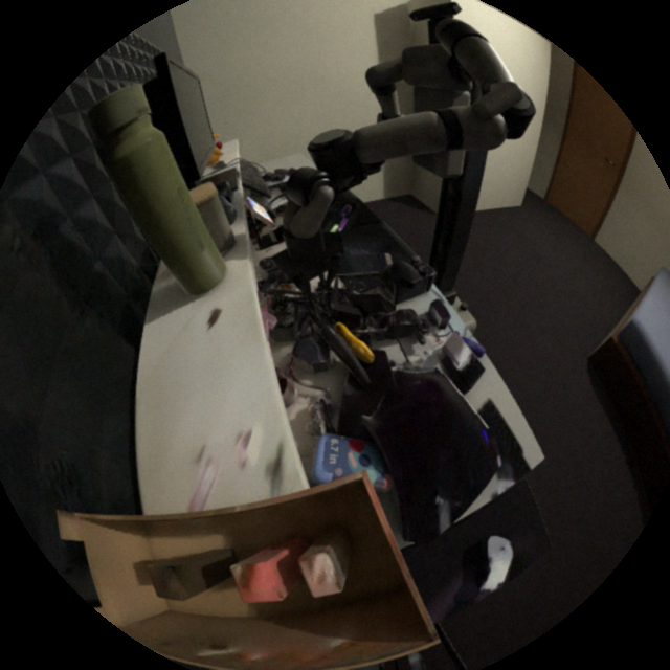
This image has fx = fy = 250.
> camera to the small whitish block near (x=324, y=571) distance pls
7.2 cm
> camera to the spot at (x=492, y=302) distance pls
139.4 cm
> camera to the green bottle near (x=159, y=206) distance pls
18.5 cm
